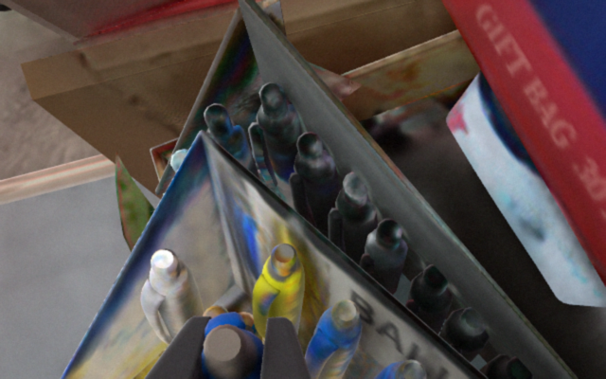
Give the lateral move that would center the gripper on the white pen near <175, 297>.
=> Left: 1.7 cm
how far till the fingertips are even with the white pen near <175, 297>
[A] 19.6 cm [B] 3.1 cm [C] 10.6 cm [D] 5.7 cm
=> B
